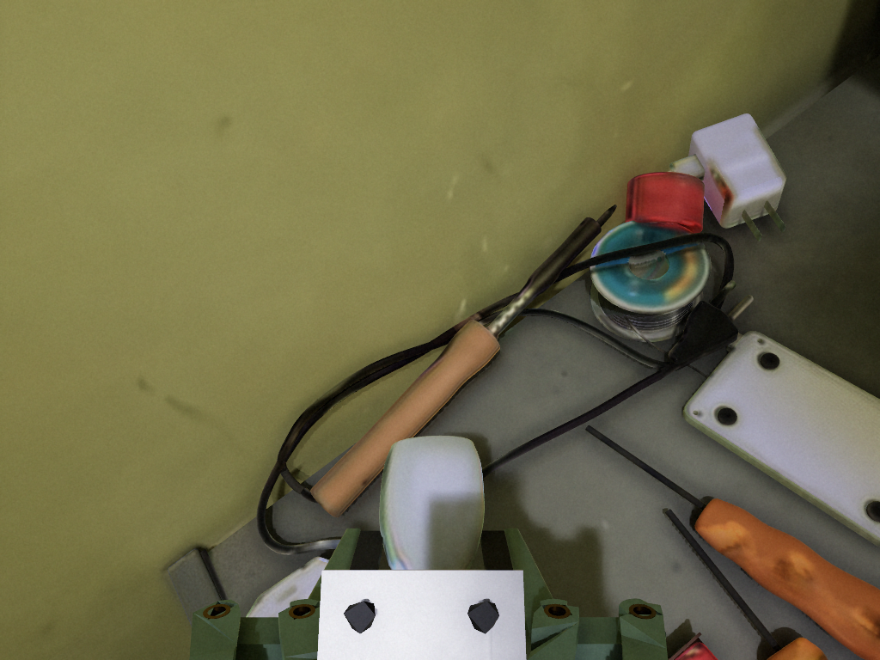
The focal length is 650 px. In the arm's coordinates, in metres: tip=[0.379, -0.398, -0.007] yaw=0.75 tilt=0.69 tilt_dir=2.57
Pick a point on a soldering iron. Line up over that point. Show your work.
Soldering iron: at (388, 428)
Where the gripper would land: (475, 605)
Error right in the image ≈ -0.037 m
Error up in the image ≈ 0.077 m
Image right, in the arm's axes = (cos(yaw), sin(yaw)) = (cos(0.75), sin(0.75)) = (0.732, 0.682)
Image up, in the arm's axes = (-sin(yaw), cos(yaw)) = (-0.682, 0.732)
Move = error right * image right + error up * image up = -0.037 * (0.732, 0.682) + 0.077 * (-0.682, 0.732) = (-0.080, 0.031) m
Goal = tip + move = (0.379, -0.398) + (-0.080, 0.031) = (0.299, -0.367) m
Length of the move = sqrt((-0.080)^2 + 0.031^2) = 0.086 m
Lined up before moving (within 0.02 m)? 0.086 >= 0.02, so no
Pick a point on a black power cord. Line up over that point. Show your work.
Black power cord: at (705, 329)
Where the gripper would land: (475, 605)
Error right in the image ≈ 0.116 m
Error up in the image ≈ 0.114 m
Image right, in the arm's axes = (cos(yaw), sin(yaw)) = (cos(0.75), sin(0.75)) = (0.732, 0.682)
Image up, in the arm's axes = (-sin(yaw), cos(yaw)) = (-0.682, 0.732)
Move = error right * image right + error up * image up = 0.116 * (0.732, 0.682) + 0.114 * (-0.682, 0.732) = (0.007, 0.163) m
Goal = tip + move = (0.379, -0.398) + (0.007, 0.163) = (0.386, -0.235) m
Length of the move = sqrt(0.007^2 + 0.163^2) = 0.163 m
Lined up before moving (within 0.02 m)? 0.163 >= 0.02, so no
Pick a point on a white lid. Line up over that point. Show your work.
White lid: at (785, 405)
Where the gripper would land: (475, 605)
Error right in the image ≈ 0.144 m
Error up in the image ≈ 0.079 m
Image right, in the arm's axes = (cos(yaw), sin(yaw)) = (cos(0.75), sin(0.75)) = (0.732, 0.682)
Image up, in the arm's axes = (-sin(yaw), cos(yaw)) = (-0.682, 0.732)
Move = error right * image right + error up * image up = 0.144 * (0.732, 0.682) + 0.079 * (-0.682, 0.732) = (0.052, 0.156) m
Goal = tip + move = (0.379, -0.398) + (0.052, 0.156) = (0.431, -0.242) m
Length of the move = sqrt(0.052^2 + 0.156^2) = 0.164 m
Lined up before moving (within 0.02 m)? 0.164 >= 0.02, so no
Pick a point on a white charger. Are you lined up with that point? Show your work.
White charger: at (735, 174)
Where the gripper would land: (475, 605)
Error right in the image ≈ 0.143 m
Error up in the image ≈ 0.193 m
Image right, in the arm's axes = (cos(yaw), sin(yaw)) = (cos(0.75), sin(0.75)) = (0.732, 0.682)
Image up, in the arm's axes = (-sin(yaw), cos(yaw)) = (-0.682, 0.732)
Move = error right * image right + error up * image up = 0.143 * (0.732, 0.682) + 0.193 * (-0.682, 0.732) = (-0.027, 0.239) m
Goal = tip + move = (0.379, -0.398) + (-0.027, 0.239) = (0.352, -0.159) m
Length of the move = sqrt((-0.027)^2 + 0.239^2) = 0.241 m
Lined up (within 0.02 m)? 0.241 >= 0.02, so no
